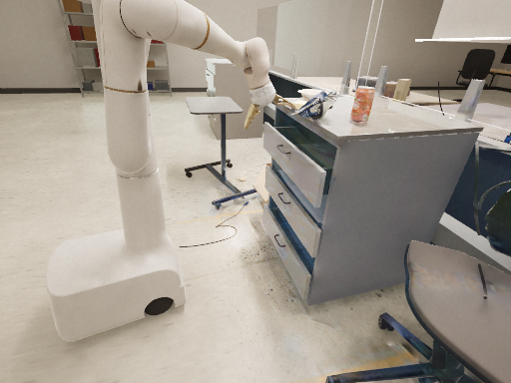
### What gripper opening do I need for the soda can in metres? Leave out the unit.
0.07

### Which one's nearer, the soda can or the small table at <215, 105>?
soda can

